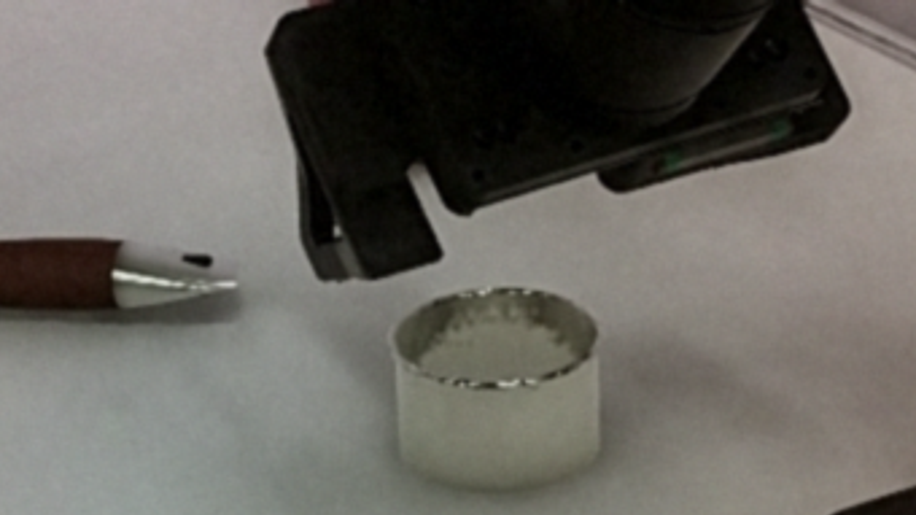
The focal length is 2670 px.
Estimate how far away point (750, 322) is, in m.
0.812
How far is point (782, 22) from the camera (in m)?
0.651
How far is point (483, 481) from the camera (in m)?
0.729
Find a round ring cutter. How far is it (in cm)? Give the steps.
Location: (518, 370)
Edge pixels: (396, 390), (598, 390)
Apparent size = 598 - 396 = 202 px
Real size ≈ 5.5 cm
Distance = focal length · real size / apparent size = 2670 · 5.5 / 202 = 72.7 cm
